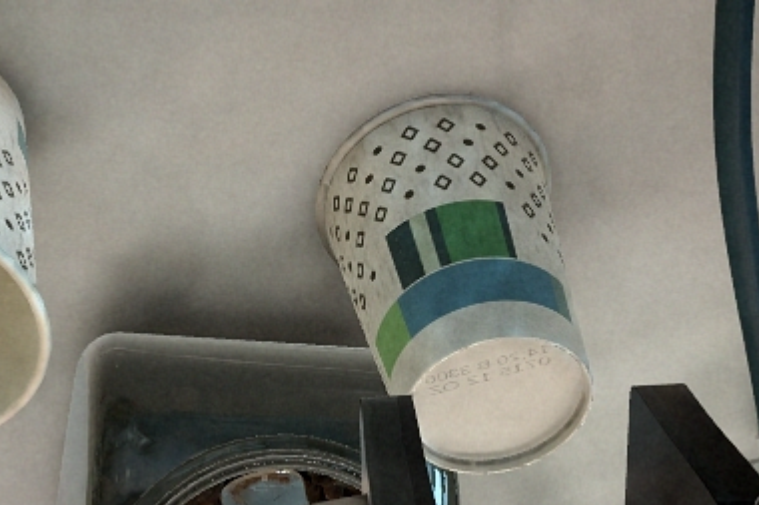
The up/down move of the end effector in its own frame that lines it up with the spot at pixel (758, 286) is 12 millimeters down.
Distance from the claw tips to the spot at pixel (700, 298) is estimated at 349 millimeters.
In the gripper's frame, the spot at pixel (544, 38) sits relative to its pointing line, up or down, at 35 millimeters up.
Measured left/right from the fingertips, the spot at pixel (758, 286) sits 82 millimeters to the right.
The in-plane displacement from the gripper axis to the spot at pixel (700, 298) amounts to 136 millimeters to the right and 75 millimeters down.
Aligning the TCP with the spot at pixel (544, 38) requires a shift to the right.
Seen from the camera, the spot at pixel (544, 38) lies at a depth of 400 millimeters.
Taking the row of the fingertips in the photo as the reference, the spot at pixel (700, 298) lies above it.
